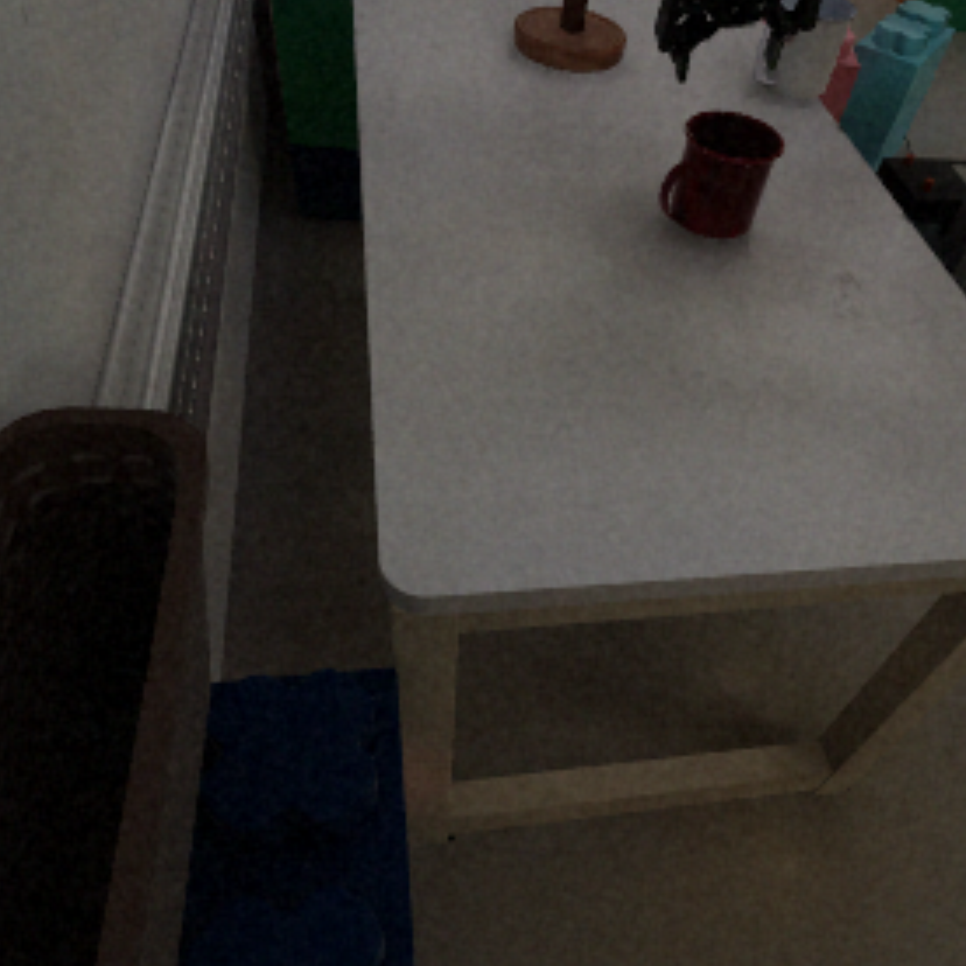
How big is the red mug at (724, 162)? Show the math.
Real size ≈ 12.8 cm
Edges: (697, 233), (742, 116)
Size in the image = sqrt((742 - 697)^2 + (233 - 116)^2) = 125 px
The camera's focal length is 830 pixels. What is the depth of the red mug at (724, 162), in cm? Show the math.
Distance from the camera = focal length * real size / size in the image = 830 * 12.8 / 125 = 85.0 cm
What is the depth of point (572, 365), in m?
0.718
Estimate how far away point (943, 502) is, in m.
0.667
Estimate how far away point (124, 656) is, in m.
0.554
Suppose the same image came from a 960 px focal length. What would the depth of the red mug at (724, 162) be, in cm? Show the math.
Distance from the camera = focal length * real size / size in the image = 960 * 12.8 / 125 = 98.3 cm
